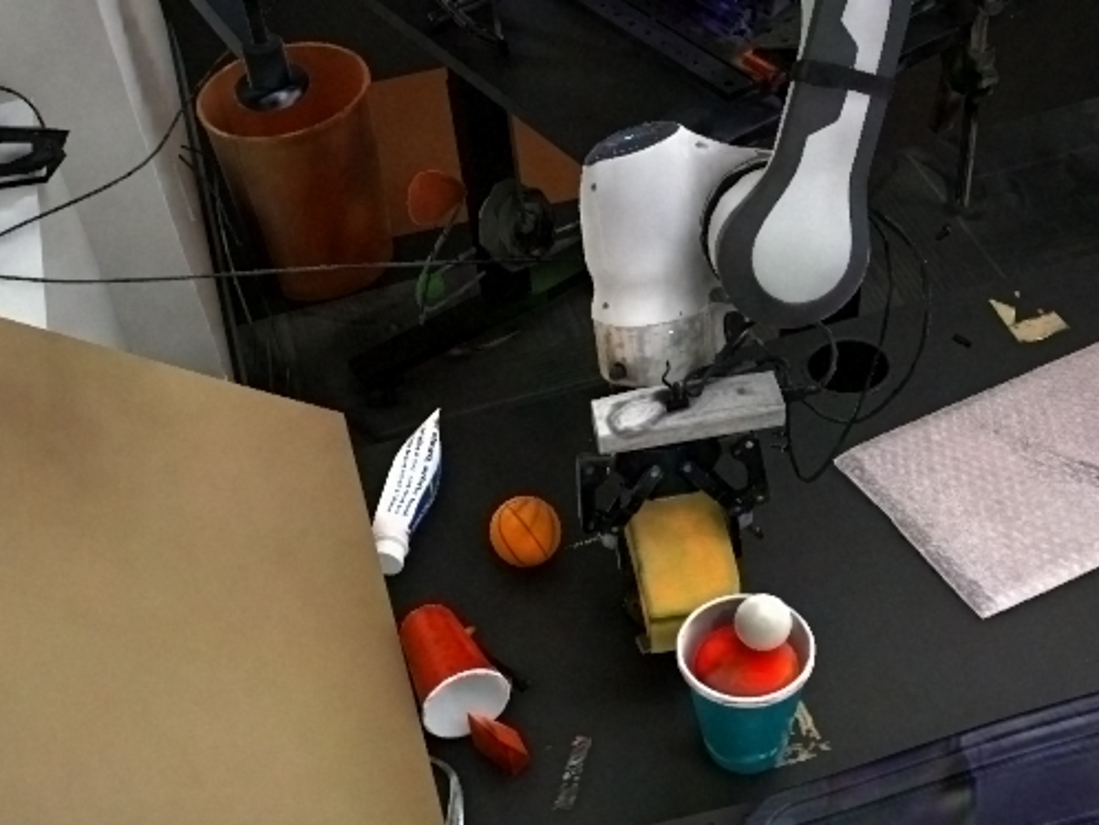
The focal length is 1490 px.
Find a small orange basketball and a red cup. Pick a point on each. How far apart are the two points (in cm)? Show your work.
Small orange basketball: pixel (524, 526), depth ≈ 125.5 cm
Red cup: pixel (473, 678), depth ≈ 120.9 cm
Difference across the image ≈ 13.1 cm
Depth difference = 125.5 − 120.9 = 4.6 cm
Distance = √(difference across the image² + depth difference²) = √(13.1² + 4.6²) = 13.9 cm
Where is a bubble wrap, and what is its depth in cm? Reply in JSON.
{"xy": [1027, 495], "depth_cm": 126.1}
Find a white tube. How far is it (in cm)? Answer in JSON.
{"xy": [393, 510], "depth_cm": 131.9}
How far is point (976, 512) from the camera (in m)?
1.256
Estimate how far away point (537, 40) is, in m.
1.534
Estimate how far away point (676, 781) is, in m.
1.131
